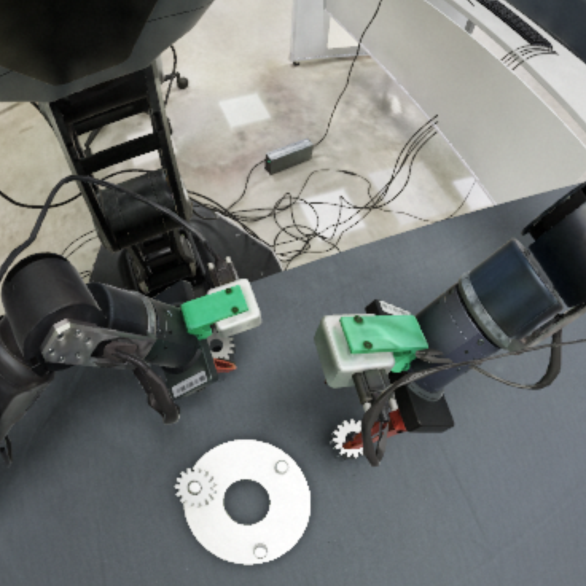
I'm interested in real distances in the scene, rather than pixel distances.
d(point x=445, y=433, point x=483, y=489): 86 mm
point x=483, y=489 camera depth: 430 mm
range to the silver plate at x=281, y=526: 398 mm
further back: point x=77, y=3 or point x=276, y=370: point x=276, y=370
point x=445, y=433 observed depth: 460 mm
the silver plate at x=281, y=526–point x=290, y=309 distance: 255 mm
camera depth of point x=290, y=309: 521 mm
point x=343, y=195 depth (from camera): 1762 mm
